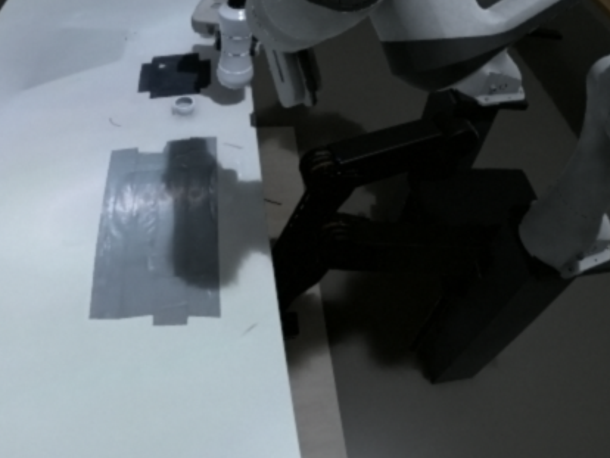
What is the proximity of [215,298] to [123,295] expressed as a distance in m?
0.132

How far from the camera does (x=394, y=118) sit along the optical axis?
208.4 cm

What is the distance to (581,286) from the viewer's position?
1639 millimetres

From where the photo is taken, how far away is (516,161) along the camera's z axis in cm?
200.3

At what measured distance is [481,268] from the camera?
1.040 meters

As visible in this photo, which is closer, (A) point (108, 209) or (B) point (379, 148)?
(A) point (108, 209)

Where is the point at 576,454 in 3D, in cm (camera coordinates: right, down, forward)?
(84.9, 71.4, 126.2)

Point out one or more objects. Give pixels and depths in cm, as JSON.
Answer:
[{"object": "white bottle", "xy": [230, 65], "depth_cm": 81.4}]

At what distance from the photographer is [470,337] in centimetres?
112.9

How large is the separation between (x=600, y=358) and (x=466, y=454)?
25.05 inches

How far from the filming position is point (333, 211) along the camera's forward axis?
3.859 feet

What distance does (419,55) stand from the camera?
0.381 metres

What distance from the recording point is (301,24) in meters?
0.348

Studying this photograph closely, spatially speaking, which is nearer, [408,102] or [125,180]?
[125,180]

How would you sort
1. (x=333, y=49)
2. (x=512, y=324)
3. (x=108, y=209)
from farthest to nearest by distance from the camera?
(x=333, y=49), (x=512, y=324), (x=108, y=209)

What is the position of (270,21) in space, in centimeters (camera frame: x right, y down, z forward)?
(-3.1, -18.1, 40.0)

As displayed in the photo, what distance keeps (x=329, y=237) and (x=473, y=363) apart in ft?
1.965

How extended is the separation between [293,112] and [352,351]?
3.523 feet
